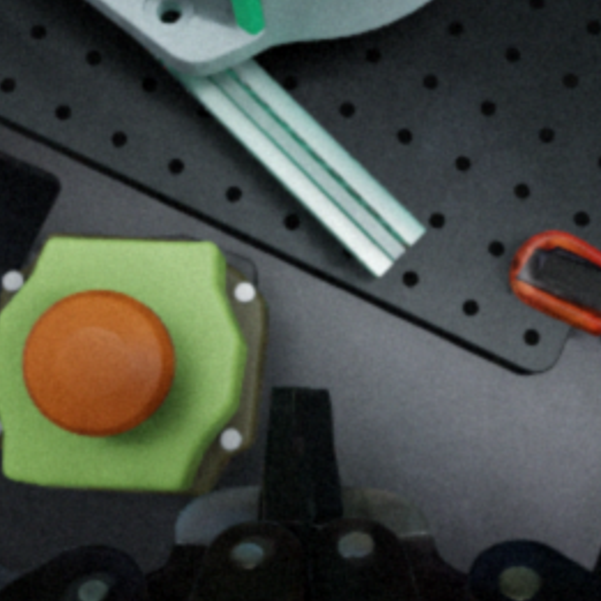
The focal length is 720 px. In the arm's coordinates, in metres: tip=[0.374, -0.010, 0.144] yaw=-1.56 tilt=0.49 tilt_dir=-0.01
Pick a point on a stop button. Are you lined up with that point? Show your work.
Stop button: pixel (143, 341)
Spot straight below the gripper: (293, 394)
Gap right in the image: about -0.041 m
Gap up in the image: about 0.018 m
Image right, in the arm's axes = (cos(yaw), sin(yaw)) = (cos(-1.56), sin(-1.56)) = (0.011, -1.000)
Image up, in the arm's axes = (-sin(yaw), cos(yaw)) = (1.000, 0.011)
Move = gap right * image right + gap up * image up = -0.041 * (0.011, -1.000) + 0.018 * (1.000, 0.011) = (0.018, 0.041) m
New position = tip + move = (0.374, -0.010) + (0.018, 0.041) = (0.392, 0.031) m
Length of the move = sqrt(0.018^2 + 0.041^2) = 0.045 m
Lined up (within 0.02 m)? 0.045 >= 0.02, so no
